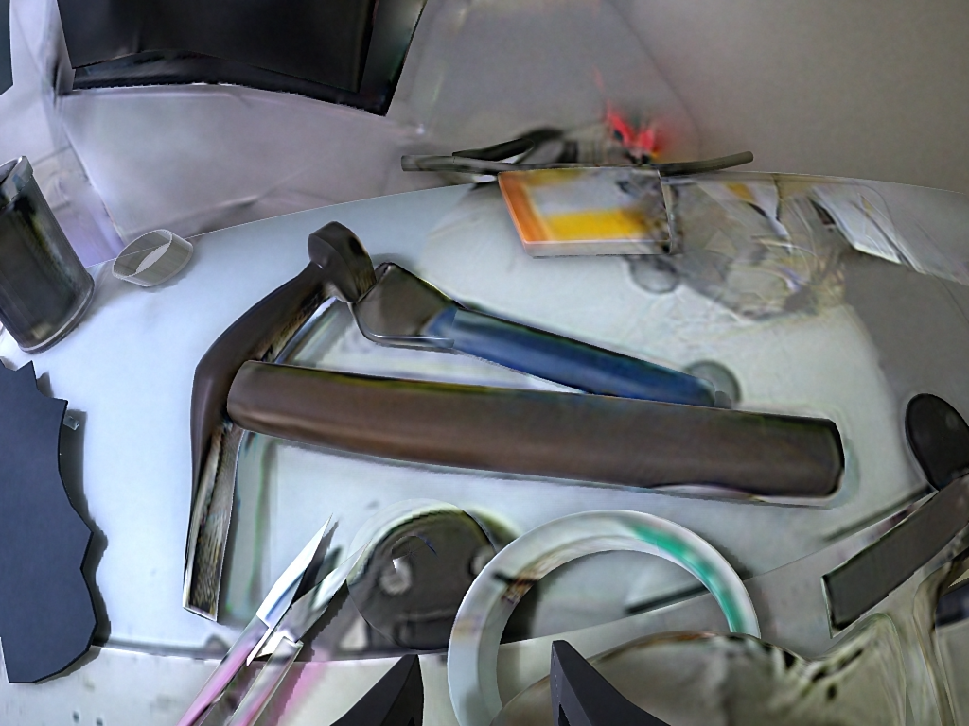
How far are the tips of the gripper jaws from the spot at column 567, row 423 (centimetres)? 7.4 centimetres
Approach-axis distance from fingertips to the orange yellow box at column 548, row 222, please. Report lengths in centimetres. 14.7 centimetres
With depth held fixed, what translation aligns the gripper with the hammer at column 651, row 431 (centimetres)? Right: 5.0 centimetres, up: 4.0 centimetres
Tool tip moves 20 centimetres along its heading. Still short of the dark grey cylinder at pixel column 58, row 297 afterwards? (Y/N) N
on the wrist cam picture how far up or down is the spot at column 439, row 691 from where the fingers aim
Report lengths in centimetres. Down: 2.6 centimetres
